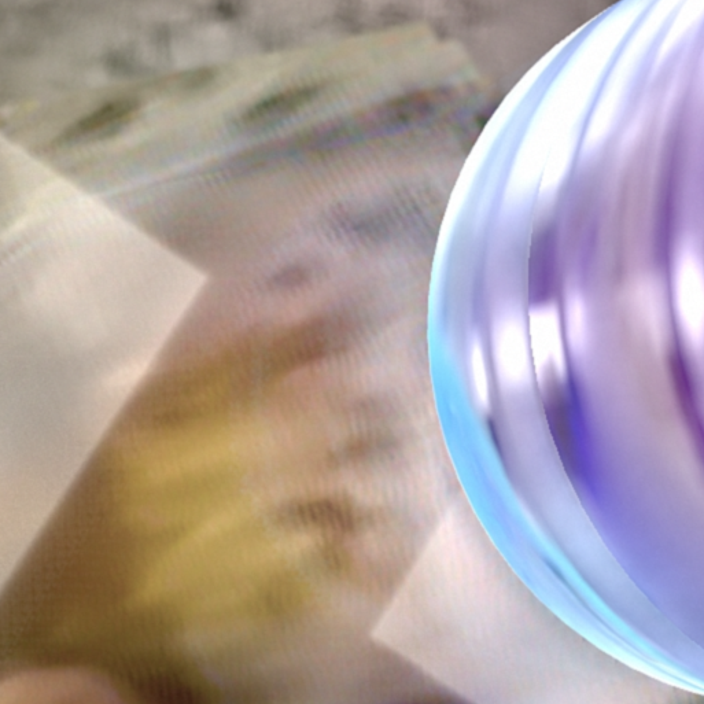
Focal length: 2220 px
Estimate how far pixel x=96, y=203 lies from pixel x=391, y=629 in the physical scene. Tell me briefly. About 17.9 cm.
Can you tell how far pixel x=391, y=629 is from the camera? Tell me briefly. Estimated at 77.1 cm.
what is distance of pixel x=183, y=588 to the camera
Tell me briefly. Maybe 75.5 cm.
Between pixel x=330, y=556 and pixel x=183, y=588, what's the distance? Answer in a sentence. That's roughly 5.2 cm.
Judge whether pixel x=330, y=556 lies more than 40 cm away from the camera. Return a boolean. true
